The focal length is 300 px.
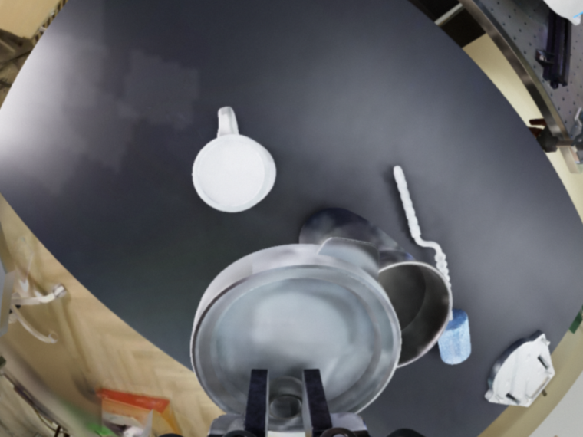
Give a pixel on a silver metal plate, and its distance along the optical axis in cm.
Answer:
(515, 366), 46.2 cm

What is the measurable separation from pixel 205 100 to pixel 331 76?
176 mm

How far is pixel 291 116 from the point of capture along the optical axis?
378 mm

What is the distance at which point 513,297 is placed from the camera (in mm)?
452

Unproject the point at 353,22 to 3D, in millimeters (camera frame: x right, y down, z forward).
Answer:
(94, -282, 361)

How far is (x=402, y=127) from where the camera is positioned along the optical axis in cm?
38.9

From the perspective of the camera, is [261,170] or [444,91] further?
[444,91]

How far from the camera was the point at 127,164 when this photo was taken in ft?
1.224

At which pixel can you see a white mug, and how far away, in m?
[231, 187], 0.267 m

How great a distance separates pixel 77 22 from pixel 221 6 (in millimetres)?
256

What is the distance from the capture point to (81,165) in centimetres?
36.7

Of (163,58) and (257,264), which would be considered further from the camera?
(163,58)

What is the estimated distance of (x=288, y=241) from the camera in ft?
1.326

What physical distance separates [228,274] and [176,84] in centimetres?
34.7

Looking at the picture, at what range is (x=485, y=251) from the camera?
0.430m

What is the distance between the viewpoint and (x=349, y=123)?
0.384 metres

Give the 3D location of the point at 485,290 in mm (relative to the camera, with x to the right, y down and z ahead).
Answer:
(343, 132, 442)

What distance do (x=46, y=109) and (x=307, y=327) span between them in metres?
0.516

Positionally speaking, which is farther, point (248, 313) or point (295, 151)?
point (295, 151)
